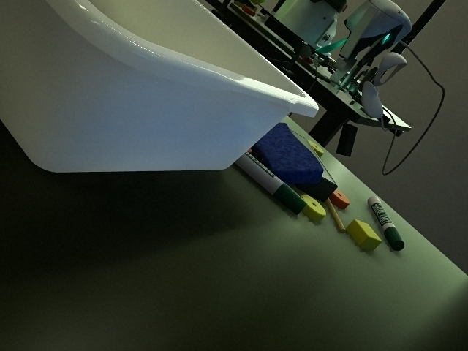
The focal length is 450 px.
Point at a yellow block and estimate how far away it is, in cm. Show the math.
Pixel: (365, 237)
Endpoints: (352, 221), (374, 249)
Size in the image = √((374 − 352)² + (249 − 221)²) = 36 px
Physical size ≈ 4.0 cm
Distance from the camera = focal length × physical size / size in the image = 450 × 4.0 / 36 = 50.0 cm
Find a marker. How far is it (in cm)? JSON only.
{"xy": [267, 176], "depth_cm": 45.1}
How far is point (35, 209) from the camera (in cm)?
23.2
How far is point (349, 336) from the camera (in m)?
0.33
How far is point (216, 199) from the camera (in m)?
0.37
